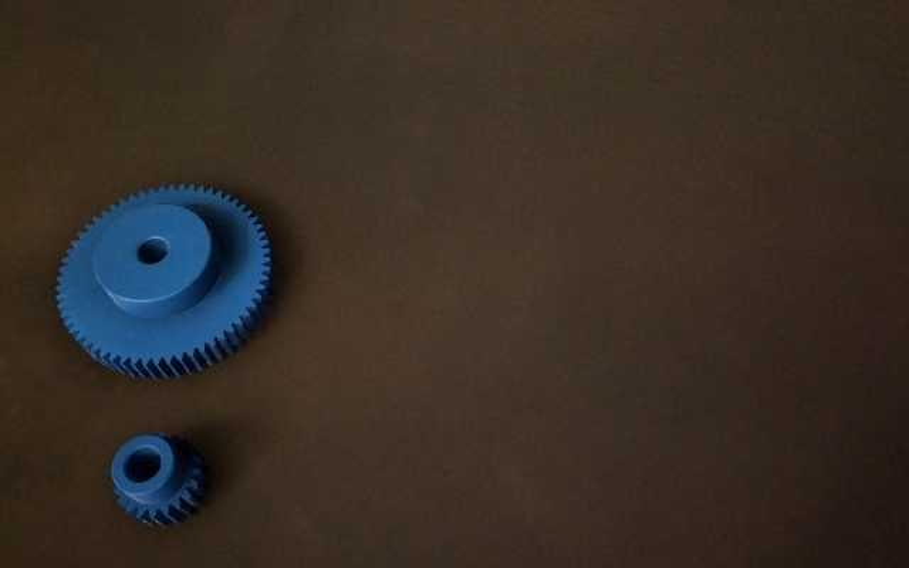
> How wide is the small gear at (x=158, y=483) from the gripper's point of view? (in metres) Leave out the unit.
0.02
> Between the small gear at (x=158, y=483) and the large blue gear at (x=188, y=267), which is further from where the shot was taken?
large blue gear
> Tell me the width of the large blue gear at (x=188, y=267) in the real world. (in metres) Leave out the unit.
0.06
